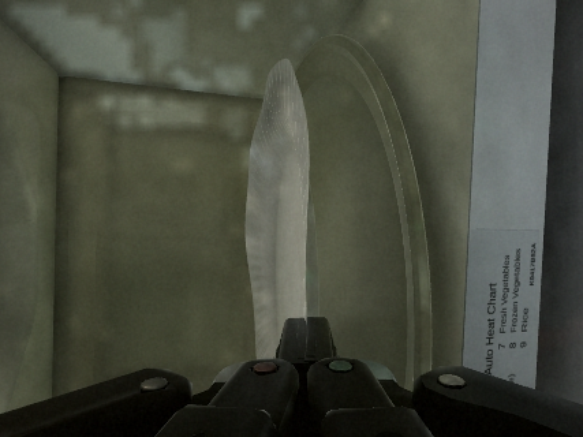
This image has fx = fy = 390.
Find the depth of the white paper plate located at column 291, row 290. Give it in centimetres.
21.3 centimetres
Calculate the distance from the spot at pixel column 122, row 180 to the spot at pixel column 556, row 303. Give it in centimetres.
36.2 centimetres
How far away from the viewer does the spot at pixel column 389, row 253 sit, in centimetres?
15.0 centimetres
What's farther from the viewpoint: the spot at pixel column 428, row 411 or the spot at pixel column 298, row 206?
The spot at pixel column 298, row 206
